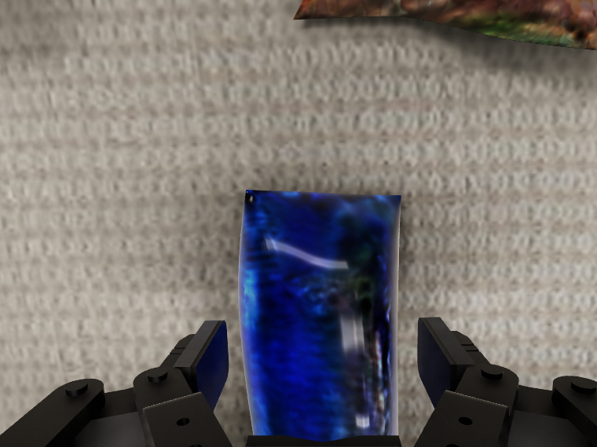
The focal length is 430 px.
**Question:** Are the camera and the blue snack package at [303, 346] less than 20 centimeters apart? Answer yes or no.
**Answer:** Yes.

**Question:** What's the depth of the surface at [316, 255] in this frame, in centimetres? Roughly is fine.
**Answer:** 14 centimeters.

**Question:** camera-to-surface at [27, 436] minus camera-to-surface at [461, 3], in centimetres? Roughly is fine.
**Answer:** -5 centimeters.

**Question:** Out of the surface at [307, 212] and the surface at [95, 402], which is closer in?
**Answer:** The surface at [95, 402].

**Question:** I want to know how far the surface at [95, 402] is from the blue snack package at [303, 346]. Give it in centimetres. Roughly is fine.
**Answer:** 6 centimeters.

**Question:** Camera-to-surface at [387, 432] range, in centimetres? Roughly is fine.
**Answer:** 14 centimeters.

